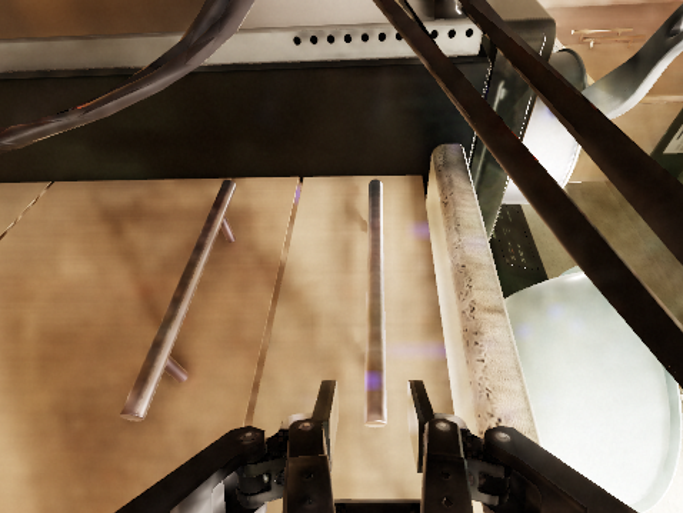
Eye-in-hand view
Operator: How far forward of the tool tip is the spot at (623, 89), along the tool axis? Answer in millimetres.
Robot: 196 millimeters.
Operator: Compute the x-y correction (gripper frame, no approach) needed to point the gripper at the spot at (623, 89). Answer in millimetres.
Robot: Right by 238 millimeters / up by 207 millimeters.
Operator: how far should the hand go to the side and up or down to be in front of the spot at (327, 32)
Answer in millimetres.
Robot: Left by 33 millimeters / up by 232 millimeters.
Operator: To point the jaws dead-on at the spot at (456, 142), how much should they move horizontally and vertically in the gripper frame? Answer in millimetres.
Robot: Right by 84 millimeters / up by 161 millimeters.
